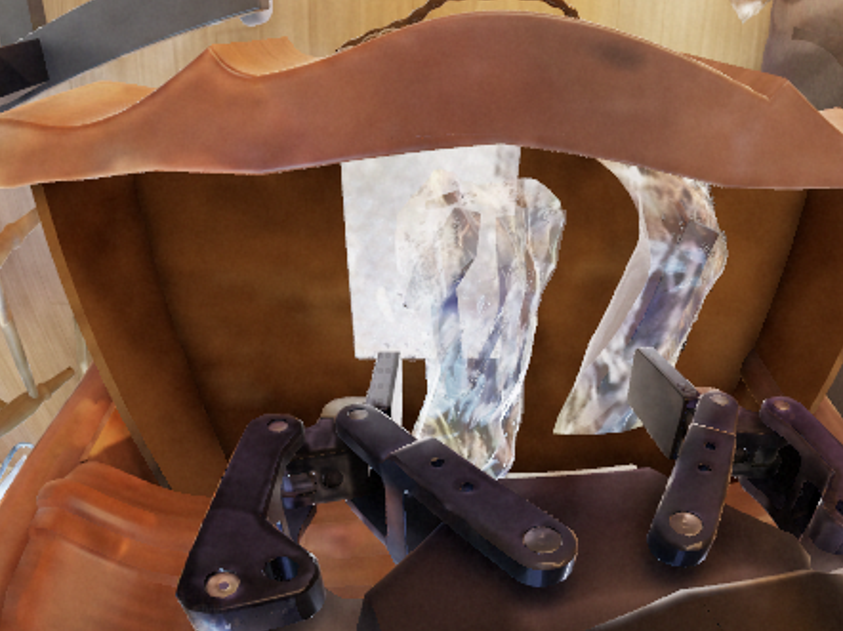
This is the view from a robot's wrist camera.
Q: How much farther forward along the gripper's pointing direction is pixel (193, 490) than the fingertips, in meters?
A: 0.075 m
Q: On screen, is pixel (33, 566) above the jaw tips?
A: Nope
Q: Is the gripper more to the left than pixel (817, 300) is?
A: Yep
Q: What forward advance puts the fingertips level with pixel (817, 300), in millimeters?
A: 55 mm
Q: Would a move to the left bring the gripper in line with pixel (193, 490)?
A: Yep
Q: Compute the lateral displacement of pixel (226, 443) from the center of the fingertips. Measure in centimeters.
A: Left by 18.4 cm
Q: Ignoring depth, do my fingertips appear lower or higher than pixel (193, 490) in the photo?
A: Higher
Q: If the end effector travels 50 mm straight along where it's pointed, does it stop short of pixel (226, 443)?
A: Yep
